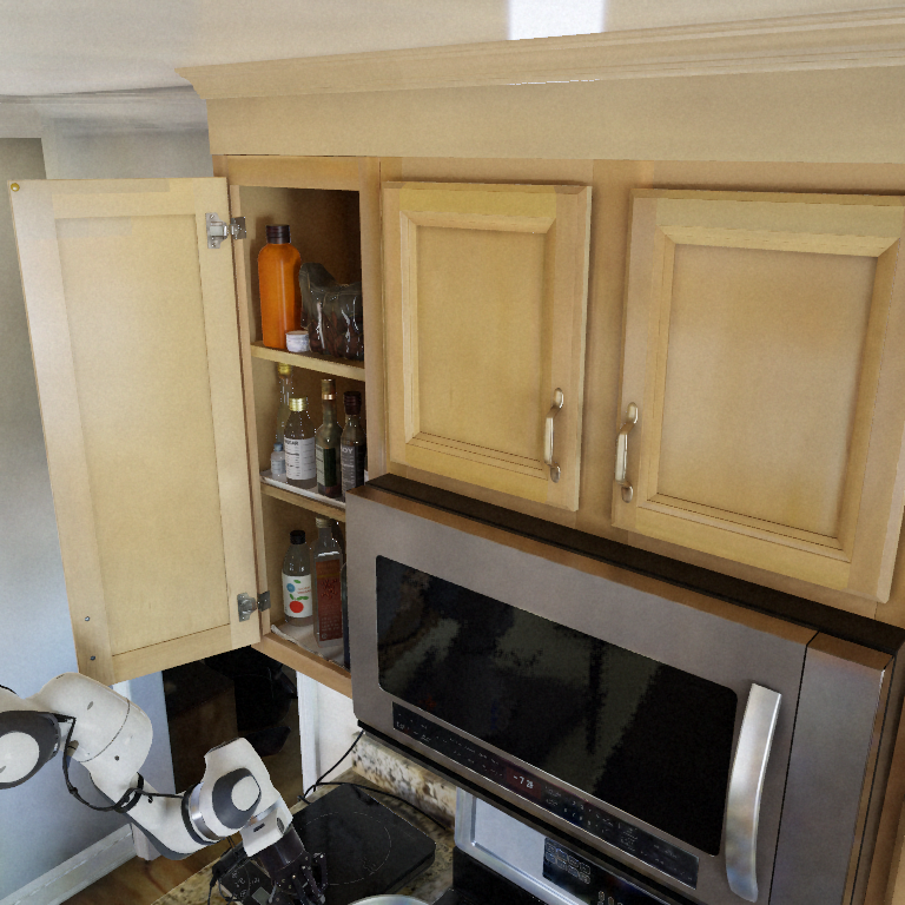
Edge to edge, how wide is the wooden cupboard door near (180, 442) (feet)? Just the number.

1.1

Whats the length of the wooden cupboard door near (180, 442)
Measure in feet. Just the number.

2.8

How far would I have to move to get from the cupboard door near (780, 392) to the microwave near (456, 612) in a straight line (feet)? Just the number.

1.7

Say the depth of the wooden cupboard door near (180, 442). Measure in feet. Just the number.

5.1

